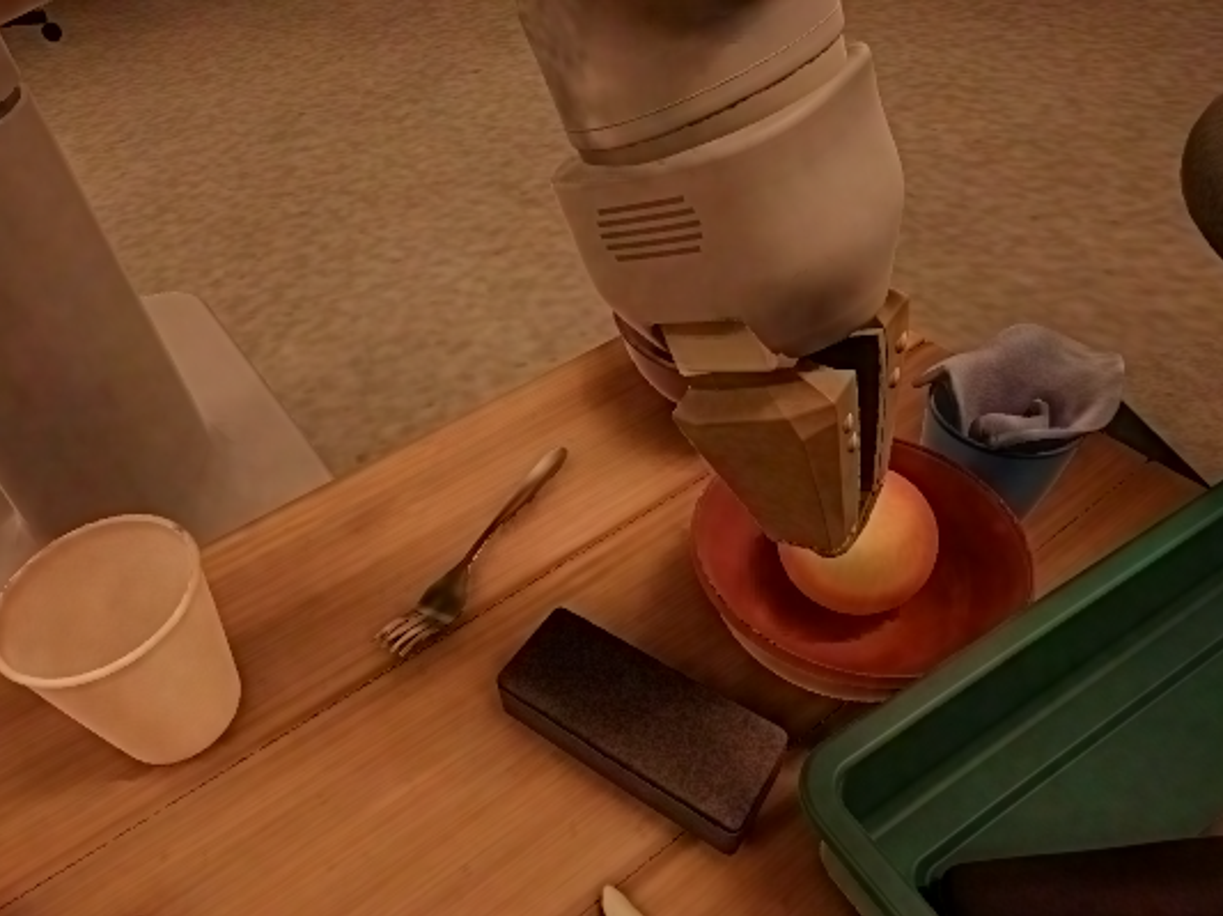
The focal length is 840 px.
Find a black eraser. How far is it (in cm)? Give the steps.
Position in the image: (634, 731)
Edge pixels: (512, 657), (766, 798)
Size in the image = sqrt((766 - 512)^2 + (798 - 657)^2) = 291 px
True size ≈ 12.5 cm
Depth = focal length * true size / size in the image = 840 * 12.5 / 291 = 36.1 cm
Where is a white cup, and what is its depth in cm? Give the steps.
Position in the image: (86, 653)
Edge pixels: (28, 560), (240, 694)
Size in the image = sqrt((240 - 28)^2 + (694 - 560)^2) = 251 px
True size ≈ 11.5 cm
Depth = focal length * true size / size in the image = 840 * 11.5 / 251 = 38.5 cm
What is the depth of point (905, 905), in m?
0.268
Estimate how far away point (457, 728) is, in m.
0.404
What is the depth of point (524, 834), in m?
0.365
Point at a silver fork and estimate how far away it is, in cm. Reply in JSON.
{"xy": [453, 595], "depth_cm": 45.5}
